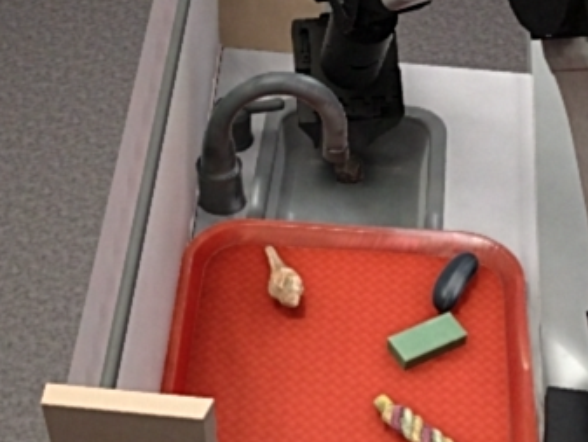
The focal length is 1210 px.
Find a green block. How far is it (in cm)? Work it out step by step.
Location: (444, 329)
Endpoints: (392, 356), (461, 326)
Size in the image = √((461 - 392)² + (356 - 326)²) = 75 px
Real size ≈ 6.4 cm
Distance from the camera = focal length · real size / size in the image = 1210 · 6.4 / 75 = 103.3 cm
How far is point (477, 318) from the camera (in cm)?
104.2
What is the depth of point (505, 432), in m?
0.967
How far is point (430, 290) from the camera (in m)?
1.060
